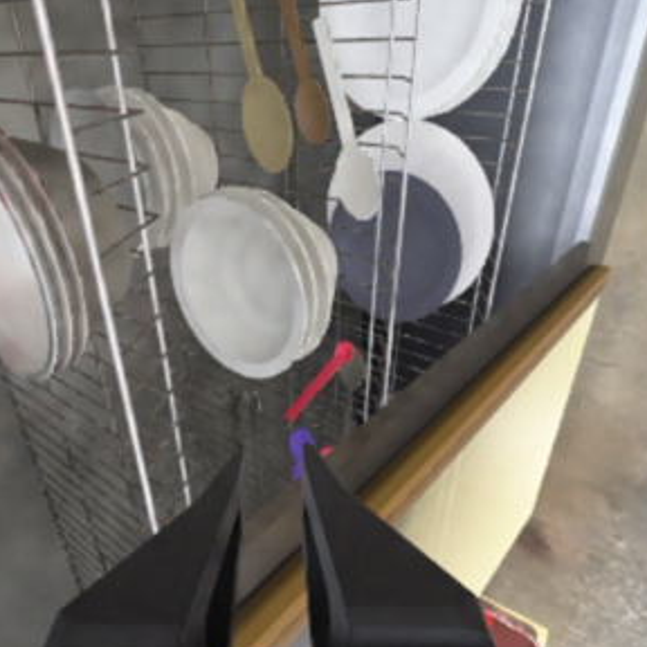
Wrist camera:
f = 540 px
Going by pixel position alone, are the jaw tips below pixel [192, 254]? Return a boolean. true
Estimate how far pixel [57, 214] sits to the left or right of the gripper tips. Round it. 11cm to the left
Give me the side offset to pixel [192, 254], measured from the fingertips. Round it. 9cm to the left
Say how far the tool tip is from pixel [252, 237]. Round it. 43cm
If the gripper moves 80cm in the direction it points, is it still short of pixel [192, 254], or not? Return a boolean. false
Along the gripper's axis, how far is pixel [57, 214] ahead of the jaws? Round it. 15cm
